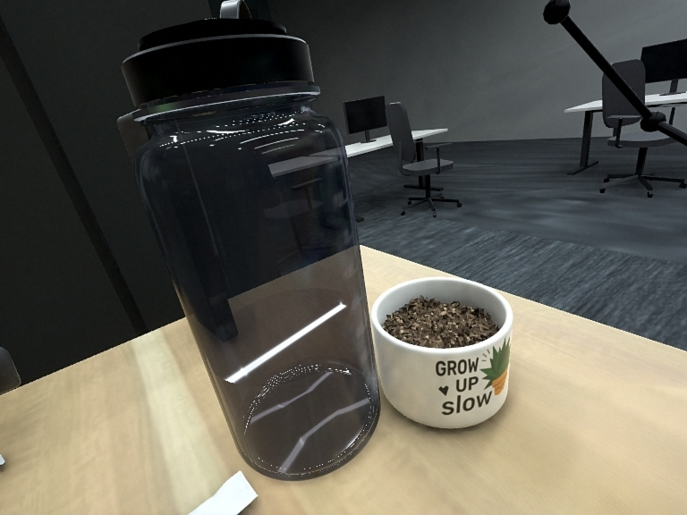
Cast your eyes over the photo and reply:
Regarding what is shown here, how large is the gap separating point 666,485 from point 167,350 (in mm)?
336

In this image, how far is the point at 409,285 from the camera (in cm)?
23.4

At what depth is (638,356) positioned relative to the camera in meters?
0.219

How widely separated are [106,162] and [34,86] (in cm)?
15.0

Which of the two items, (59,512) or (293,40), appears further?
(59,512)

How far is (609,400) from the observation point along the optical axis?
19.3 centimetres

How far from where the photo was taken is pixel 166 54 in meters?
0.107

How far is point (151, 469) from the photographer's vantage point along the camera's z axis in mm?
195

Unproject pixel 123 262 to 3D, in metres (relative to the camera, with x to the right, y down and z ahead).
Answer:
(-0.458, 0.010, 0.715)

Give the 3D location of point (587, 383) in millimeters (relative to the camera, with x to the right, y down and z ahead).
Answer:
(147, 76, 206)

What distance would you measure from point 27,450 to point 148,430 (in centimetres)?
7.9

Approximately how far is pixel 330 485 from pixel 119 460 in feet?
0.430

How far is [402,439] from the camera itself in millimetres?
190

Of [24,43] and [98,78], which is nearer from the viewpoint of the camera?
[24,43]

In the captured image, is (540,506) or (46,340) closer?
(540,506)

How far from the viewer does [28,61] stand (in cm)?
56.7

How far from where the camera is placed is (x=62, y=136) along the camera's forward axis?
2.010 feet
